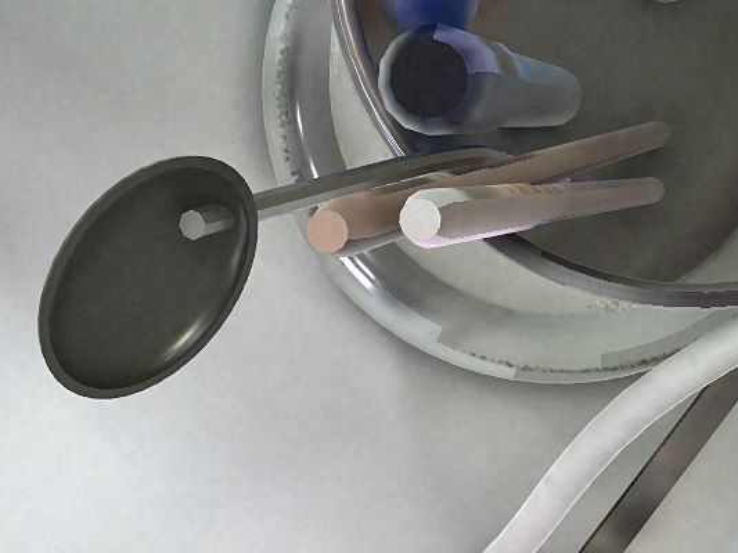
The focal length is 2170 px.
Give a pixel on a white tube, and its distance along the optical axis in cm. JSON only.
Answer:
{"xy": [533, 532], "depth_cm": 32.7}

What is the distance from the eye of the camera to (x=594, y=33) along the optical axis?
445 mm

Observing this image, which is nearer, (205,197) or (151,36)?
(205,197)

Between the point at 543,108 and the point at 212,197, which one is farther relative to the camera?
the point at 543,108

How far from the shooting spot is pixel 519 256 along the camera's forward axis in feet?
0.94

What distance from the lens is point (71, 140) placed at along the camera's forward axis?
0.45 metres

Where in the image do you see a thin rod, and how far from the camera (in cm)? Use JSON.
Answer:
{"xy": [420, 219], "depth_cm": 21.2}

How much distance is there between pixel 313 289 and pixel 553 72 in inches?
3.55

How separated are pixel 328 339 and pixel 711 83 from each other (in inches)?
3.73

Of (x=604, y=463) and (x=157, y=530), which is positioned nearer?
(x=604, y=463)

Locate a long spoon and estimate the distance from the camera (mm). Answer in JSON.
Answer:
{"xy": [194, 220], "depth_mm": 224}

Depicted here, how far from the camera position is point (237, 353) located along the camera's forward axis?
0.45m

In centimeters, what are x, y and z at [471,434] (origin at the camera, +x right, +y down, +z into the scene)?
(2.1, 3.3, 45.0)

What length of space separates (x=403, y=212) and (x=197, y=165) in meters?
0.02

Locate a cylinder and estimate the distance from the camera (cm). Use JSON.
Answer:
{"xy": [460, 67], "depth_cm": 26.5}

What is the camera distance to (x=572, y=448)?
0.31 metres

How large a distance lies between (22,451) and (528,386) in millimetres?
105

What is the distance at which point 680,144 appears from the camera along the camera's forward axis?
1.457 feet

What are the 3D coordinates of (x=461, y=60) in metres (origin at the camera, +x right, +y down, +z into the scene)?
(0.011, -0.026, 0.265)

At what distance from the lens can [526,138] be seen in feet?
1.46

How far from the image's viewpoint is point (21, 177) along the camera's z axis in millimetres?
449
